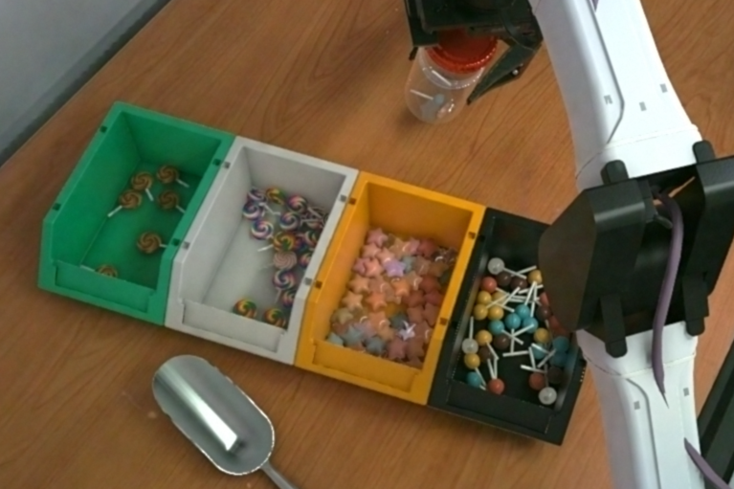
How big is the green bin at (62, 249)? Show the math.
Actual size: about 18.6 cm
Opposite edges: (91, 303), (163, 114)
Size in the image = sqrt((163 - 91)^2 + (303 - 114)^2) = 202 px
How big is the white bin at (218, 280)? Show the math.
Actual size: about 18.6 cm
Opposite edges: (222, 343), (288, 150)
Size in the image = sqrt((288 - 222)^2 + (343 - 150)^2) = 204 px
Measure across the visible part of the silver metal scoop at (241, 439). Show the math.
Actual size: about 5.8 cm
Opposite edges: (214, 465), (266, 416)
Size in the image = sqrt((266 - 214)^2 + (465 - 416)^2) = 71 px
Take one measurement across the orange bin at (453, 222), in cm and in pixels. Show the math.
Actual size: about 18.6 cm
Opposite edges: (356, 384), (416, 186)
Size in the image = sqrt((416 - 356)^2 + (384 - 186)^2) = 207 px
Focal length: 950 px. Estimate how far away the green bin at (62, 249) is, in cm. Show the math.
Distance = focal length * actual size / size in the image = 950 * 18.6 / 202 = 87.5 cm
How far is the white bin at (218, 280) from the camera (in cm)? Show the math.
Distance = focal length * actual size / size in the image = 950 * 18.6 / 204 = 86.6 cm
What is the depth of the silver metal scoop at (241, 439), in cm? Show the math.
Distance = focal length * actual size / size in the image = 950 * 5.8 / 71 = 77.6 cm
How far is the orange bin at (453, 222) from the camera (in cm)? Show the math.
Distance = focal length * actual size / size in the image = 950 * 18.6 / 207 = 85.4 cm
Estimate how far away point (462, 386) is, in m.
0.805
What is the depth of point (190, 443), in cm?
81.6
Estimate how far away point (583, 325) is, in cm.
55.9
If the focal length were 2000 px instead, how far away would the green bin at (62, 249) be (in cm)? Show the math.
Distance = focal length * actual size / size in the image = 2000 * 18.6 / 202 = 184.2 cm
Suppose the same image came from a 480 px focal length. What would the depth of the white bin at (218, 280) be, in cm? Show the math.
Distance = focal length * actual size / size in the image = 480 * 18.6 / 204 = 43.8 cm
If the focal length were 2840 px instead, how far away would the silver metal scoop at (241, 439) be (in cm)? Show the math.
Distance = focal length * actual size / size in the image = 2840 * 5.8 / 71 = 232.0 cm
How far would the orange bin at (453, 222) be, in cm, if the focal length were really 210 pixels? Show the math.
Distance = focal length * actual size / size in the image = 210 * 18.6 / 207 = 18.9 cm
